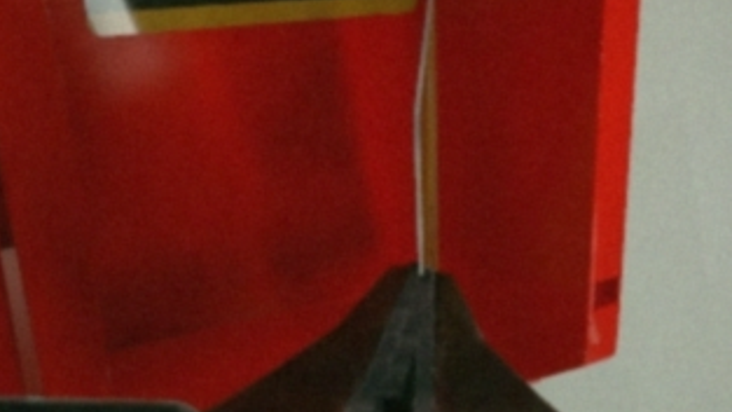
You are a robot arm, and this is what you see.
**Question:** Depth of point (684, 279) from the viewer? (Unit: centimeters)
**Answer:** Roughly 30.7 centimeters.

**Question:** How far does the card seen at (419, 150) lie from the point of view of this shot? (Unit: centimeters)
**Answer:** Estimated at 12.2 centimeters.

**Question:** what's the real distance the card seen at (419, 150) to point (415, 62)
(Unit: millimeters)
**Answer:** 110 millimeters or so.

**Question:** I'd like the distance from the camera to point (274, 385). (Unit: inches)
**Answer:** I'd estimate 3.6 inches.

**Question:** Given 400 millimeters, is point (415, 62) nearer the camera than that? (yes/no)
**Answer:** Yes.

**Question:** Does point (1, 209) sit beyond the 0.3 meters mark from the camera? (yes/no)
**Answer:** No.

